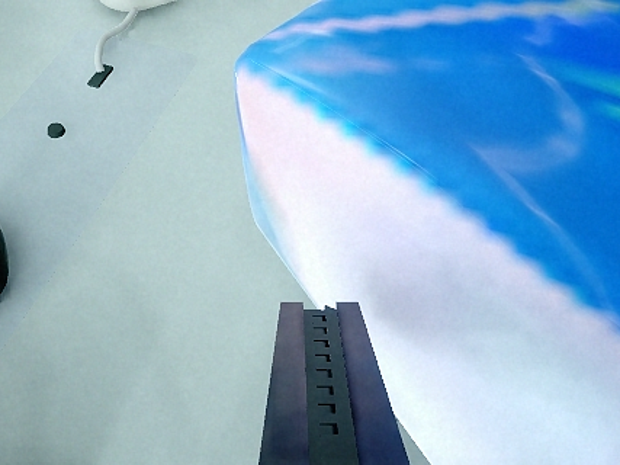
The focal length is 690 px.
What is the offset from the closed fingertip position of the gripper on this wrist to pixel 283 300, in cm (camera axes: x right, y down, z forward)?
(-1.0, 0.5, 11.6)

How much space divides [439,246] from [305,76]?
35 millimetres

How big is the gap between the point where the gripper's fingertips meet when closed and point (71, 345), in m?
0.129

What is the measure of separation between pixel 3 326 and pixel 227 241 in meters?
0.077

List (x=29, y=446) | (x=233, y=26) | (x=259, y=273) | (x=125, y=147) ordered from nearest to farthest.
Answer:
(x=29, y=446)
(x=259, y=273)
(x=125, y=147)
(x=233, y=26)

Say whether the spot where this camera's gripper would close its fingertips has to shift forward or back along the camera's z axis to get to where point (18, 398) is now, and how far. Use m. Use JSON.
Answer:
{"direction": "forward", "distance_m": 0.091}

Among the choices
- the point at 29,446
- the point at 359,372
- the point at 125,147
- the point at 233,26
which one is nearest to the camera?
the point at 359,372

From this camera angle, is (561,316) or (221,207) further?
(221,207)

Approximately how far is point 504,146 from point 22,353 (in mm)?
168

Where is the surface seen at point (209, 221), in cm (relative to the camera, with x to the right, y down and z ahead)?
(-3.6, -0.4, 24.4)

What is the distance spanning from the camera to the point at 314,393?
8.5cm

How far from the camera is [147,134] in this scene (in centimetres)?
26.9

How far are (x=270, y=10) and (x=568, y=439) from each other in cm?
26.5

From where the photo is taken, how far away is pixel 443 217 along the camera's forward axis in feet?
0.325

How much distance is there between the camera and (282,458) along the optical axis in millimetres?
72

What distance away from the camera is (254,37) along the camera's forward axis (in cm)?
30.8

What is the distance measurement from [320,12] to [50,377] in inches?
5.60

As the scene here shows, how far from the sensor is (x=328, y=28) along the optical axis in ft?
0.384

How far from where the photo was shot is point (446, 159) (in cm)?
9.9

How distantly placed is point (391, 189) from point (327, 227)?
0.84 inches

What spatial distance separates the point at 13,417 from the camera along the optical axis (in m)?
0.198

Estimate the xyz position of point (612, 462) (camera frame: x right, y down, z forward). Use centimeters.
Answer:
(4.0, 3.0, 9.2)

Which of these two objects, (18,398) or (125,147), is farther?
(125,147)

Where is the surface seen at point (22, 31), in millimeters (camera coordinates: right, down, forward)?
(-128, -90, 304)

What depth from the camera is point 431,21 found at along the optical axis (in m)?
0.113

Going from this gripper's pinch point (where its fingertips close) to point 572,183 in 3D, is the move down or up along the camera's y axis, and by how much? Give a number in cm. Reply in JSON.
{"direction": "up", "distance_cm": 2.4}

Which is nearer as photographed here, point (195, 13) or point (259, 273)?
point (259, 273)
